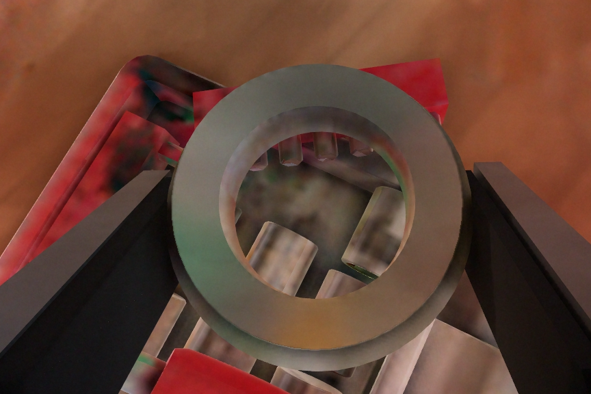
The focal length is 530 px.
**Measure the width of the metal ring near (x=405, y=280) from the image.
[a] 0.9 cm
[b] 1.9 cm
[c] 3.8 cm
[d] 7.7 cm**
c

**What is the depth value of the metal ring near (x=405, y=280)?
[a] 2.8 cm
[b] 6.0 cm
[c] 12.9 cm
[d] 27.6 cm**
b

